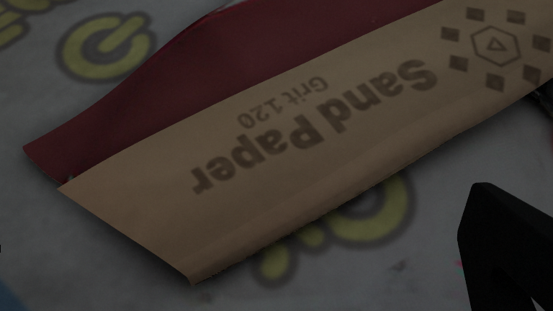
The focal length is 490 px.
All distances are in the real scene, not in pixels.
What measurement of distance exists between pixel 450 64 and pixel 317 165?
69 mm

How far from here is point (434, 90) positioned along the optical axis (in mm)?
189

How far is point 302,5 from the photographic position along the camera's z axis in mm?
248

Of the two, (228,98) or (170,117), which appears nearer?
(228,98)

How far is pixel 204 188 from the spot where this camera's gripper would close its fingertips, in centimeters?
7.9

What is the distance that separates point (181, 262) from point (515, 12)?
16.8 cm

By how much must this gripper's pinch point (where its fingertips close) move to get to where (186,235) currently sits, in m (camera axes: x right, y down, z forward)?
(-0.021, 0.016, 0.072)

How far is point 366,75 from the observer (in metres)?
0.19

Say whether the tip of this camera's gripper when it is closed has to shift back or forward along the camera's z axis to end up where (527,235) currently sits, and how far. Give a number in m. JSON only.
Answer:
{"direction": "back", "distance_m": 0.024}

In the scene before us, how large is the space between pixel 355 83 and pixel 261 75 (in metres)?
0.05

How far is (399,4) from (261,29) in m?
0.07

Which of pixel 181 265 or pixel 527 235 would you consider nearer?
pixel 527 235

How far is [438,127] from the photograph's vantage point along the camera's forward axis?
188mm

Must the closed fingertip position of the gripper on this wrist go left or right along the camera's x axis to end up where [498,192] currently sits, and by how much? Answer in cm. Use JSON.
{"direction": "right", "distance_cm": 4.6}

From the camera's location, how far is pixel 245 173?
0.17 meters

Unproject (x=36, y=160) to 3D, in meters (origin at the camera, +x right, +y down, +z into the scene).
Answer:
(-0.099, 0.002, 0.203)

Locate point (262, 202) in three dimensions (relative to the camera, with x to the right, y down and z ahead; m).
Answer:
(-0.005, 0.016, 0.170)

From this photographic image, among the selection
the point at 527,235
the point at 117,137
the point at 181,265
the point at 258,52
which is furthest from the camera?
the point at 258,52

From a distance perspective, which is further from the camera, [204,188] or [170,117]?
[170,117]

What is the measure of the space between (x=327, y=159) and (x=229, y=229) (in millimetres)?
43

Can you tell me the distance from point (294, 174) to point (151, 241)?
0.176 ft

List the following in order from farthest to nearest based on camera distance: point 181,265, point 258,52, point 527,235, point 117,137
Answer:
point 258,52 → point 117,137 → point 181,265 → point 527,235

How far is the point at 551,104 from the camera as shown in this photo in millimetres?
215

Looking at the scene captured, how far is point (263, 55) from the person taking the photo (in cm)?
23.1

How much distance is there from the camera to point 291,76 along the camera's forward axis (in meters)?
0.19

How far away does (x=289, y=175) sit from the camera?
17.3cm

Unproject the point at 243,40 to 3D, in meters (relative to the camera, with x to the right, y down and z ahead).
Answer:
(-0.016, -0.055, 0.237)
